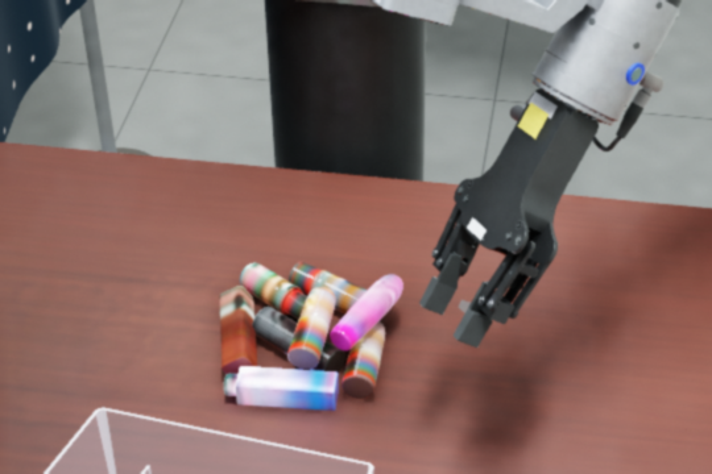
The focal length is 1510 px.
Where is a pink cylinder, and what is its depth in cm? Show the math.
Pixel: (352, 328)
Endpoints: (334, 344), (367, 311)
Size in the image = √((367 − 334)² + (344 − 311)²) = 47 px
True size ≈ 3.2 cm
Depth = focal length × true size / size in the image = 1510 × 3.2 / 47 = 102.8 cm
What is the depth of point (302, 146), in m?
1.243
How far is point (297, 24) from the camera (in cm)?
116.5
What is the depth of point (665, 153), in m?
2.455
